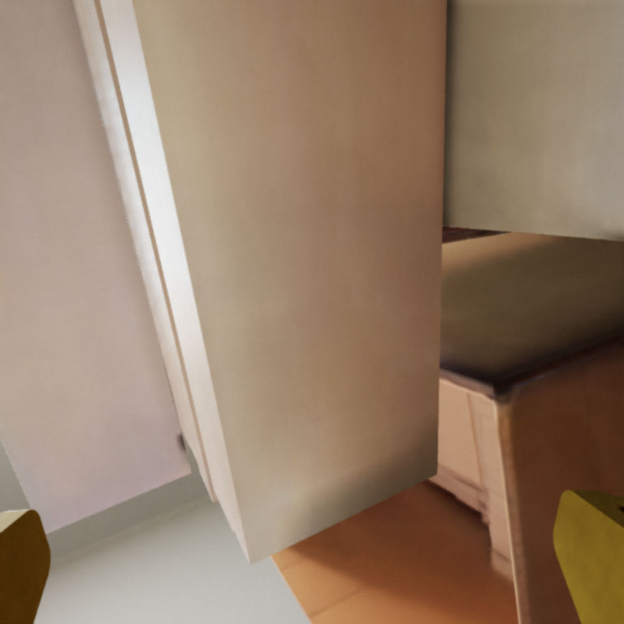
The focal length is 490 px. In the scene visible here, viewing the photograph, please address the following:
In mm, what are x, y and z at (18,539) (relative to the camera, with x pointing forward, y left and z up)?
(82, 49, -38)

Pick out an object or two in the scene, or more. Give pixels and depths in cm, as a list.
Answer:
- long rectangular packaging [231, 87]: 7.0 cm

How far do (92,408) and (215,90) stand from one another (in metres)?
0.136

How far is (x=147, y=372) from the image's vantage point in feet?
0.577

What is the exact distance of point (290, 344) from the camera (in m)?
0.089

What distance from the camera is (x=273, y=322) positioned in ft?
0.282

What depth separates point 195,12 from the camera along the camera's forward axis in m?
0.065

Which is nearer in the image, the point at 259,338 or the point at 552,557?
the point at 259,338

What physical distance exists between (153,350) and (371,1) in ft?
0.439

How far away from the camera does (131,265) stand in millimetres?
161

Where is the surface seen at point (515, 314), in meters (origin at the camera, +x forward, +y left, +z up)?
(0.311, -0.129, -0.002)

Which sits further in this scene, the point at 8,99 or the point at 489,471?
the point at 489,471

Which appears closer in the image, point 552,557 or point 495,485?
point 552,557

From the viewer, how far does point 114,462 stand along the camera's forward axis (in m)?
0.181

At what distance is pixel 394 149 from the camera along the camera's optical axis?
8.5 centimetres

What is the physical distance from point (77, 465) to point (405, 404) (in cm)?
12.8

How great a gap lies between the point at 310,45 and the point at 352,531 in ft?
2.617

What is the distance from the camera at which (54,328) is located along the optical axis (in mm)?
156
